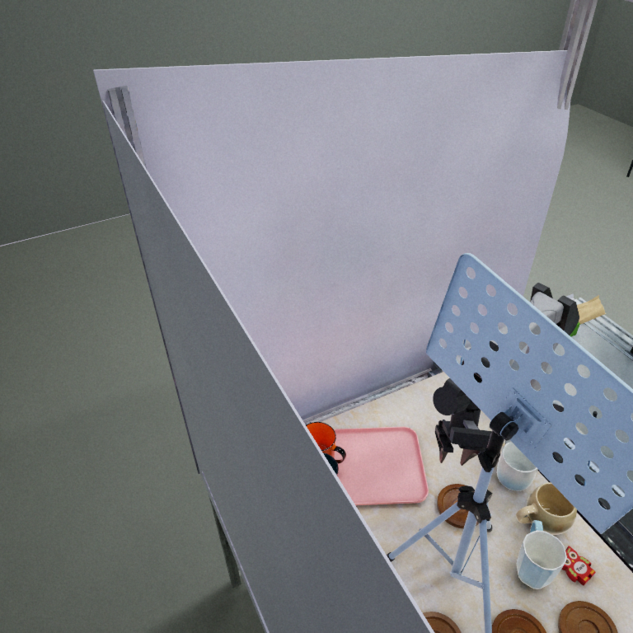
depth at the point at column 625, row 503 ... 0.8 metres
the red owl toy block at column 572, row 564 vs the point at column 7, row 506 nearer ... The red owl toy block at column 572, row 564
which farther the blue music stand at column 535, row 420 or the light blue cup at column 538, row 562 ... The light blue cup
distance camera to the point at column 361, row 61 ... 1.1 metres
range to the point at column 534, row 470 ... 1.3 metres
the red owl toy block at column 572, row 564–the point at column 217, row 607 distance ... 1.2 metres
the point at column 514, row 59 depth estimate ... 1.2 metres
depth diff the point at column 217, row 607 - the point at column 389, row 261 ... 0.5 metres
